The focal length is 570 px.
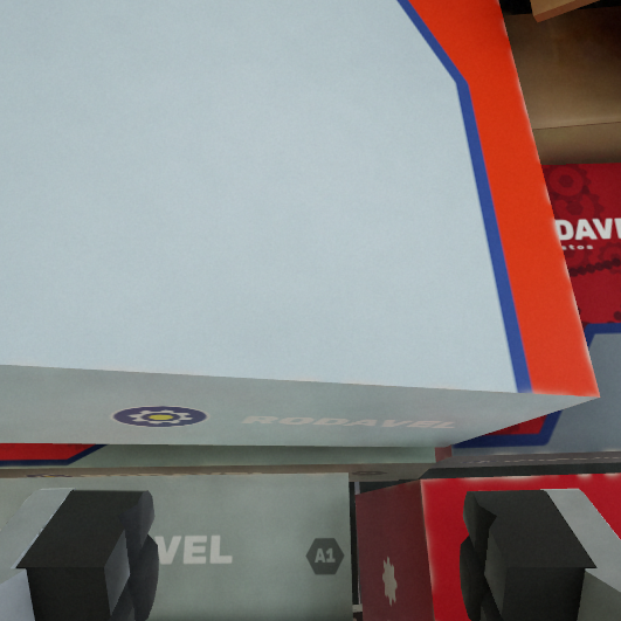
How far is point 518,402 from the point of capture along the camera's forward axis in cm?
11.9

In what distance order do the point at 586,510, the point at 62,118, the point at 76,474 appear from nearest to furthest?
the point at 586,510 < the point at 62,118 < the point at 76,474

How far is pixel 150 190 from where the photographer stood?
9.8 centimetres

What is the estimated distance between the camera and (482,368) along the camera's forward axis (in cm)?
10.9

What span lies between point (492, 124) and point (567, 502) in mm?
100

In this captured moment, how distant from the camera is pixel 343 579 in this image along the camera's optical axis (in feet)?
0.496

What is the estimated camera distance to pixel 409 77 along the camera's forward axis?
13.6 centimetres

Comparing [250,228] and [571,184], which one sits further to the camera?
[571,184]

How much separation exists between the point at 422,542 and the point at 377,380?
5.6 cm

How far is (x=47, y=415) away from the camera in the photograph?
107 millimetres

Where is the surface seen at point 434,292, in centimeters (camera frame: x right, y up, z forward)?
(2.5, 0.3, 11.2)

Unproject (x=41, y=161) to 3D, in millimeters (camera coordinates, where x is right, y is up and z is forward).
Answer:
(-44, 24, 93)

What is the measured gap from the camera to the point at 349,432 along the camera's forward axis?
0.138 m

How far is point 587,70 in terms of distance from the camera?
0.179m

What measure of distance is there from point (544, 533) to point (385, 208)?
0.071m

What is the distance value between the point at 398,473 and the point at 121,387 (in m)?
0.116

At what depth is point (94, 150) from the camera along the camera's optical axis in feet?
0.319

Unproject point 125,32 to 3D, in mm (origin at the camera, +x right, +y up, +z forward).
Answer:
(-35, 53, 110)

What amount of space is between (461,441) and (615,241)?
0.086m

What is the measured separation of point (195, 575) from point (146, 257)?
0.329 feet

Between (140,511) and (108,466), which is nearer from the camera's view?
(140,511)

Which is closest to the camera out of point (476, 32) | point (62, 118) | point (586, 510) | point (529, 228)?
point (586, 510)

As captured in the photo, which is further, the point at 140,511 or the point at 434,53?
the point at 434,53
